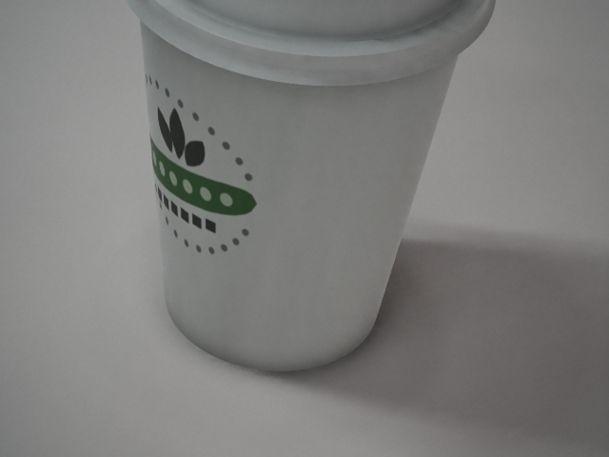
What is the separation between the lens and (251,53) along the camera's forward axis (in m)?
0.507

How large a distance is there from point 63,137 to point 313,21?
6.74 inches

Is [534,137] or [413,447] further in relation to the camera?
[534,137]

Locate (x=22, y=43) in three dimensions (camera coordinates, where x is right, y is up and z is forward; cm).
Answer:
(-8.8, 5.8, 69.4)

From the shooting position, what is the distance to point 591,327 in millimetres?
615

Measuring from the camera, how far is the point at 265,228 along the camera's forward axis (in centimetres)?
55.0

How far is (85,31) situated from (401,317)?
15.8cm

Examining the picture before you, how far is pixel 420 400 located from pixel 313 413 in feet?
0.096

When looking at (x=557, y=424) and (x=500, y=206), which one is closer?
(x=557, y=424)

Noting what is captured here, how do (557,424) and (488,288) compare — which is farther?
(488,288)

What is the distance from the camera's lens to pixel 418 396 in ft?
1.926

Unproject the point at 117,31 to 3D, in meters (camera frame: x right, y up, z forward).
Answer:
(-0.059, 0.062, 0.704)

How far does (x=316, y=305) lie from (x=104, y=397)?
6.0cm

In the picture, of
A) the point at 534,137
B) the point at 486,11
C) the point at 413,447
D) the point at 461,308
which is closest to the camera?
the point at 486,11

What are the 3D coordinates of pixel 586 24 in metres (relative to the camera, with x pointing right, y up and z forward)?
(0.093, 0.067, 0.732)

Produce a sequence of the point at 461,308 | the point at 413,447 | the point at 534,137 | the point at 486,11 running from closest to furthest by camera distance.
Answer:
the point at 486,11, the point at 413,447, the point at 461,308, the point at 534,137

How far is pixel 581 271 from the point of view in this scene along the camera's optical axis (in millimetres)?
633

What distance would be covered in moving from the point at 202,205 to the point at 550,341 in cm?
11.4

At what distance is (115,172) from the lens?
2.128 ft

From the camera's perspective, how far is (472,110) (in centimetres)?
68.8

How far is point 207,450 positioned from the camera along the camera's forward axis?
1.852 feet

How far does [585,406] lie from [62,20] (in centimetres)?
22.2

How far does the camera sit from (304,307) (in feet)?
1.875
